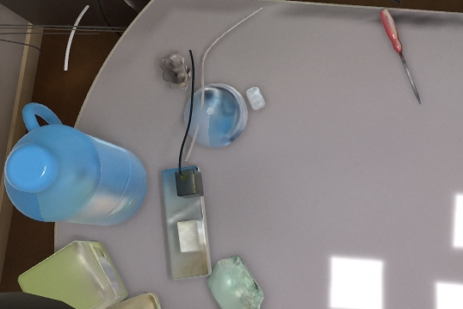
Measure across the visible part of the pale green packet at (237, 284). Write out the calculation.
Real span ≈ 6.9 cm
Edges: (215, 299), (252, 276)
Span in pixels = √((252 − 215)² + (299 − 276)²) = 44 px
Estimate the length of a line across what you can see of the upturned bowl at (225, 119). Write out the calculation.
Real span ≈ 10.7 cm
Edges: (215, 146), (223, 84)
Span in pixels = √((223 − 215)² + (146 − 84)²) = 63 px
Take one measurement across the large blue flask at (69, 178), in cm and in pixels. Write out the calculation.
Real span ≈ 13.4 cm
Edges: (47, 221), (92, 136)
Span in pixels = √((92 − 47)² + (221 − 136)²) = 96 px
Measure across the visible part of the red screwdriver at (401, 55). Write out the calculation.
Real span ≈ 17.5 cm
Edges: (383, 10), (420, 104)
Span in pixels = √((420 − 383)² + (104 − 10)²) = 101 px
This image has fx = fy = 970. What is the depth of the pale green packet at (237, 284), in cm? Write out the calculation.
Distance from the camera = focal length × real span / span in pixels = 970 × 6.9 / 44 = 152.1 cm
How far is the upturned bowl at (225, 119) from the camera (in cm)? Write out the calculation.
Distance from the camera = focal length × real span / span in pixels = 970 × 10.7 / 63 = 164.7 cm
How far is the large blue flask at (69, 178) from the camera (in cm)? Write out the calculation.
Distance from the camera = focal length × real span / span in pixels = 970 × 13.4 / 96 = 135.4 cm
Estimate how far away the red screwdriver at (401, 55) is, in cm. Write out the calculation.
Distance from the camera = focal length × real span / span in pixels = 970 × 17.5 / 101 = 168.1 cm
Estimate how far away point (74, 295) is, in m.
1.481
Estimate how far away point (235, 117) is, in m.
1.631
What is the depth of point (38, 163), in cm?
128.9
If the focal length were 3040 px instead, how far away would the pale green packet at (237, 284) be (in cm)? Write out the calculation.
Distance from the camera = focal length × real span / span in pixels = 3040 × 6.9 / 44 = 476.7 cm
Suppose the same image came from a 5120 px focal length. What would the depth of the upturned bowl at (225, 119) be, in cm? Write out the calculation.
Distance from the camera = focal length × real span / span in pixels = 5120 × 10.7 / 63 = 869.6 cm
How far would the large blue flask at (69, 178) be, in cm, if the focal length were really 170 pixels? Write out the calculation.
Distance from the camera = focal length × real span / span in pixels = 170 × 13.4 / 96 = 23.7 cm
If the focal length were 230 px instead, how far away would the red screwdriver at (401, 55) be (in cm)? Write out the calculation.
Distance from the camera = focal length × real span / span in pixels = 230 × 17.5 / 101 = 39.9 cm
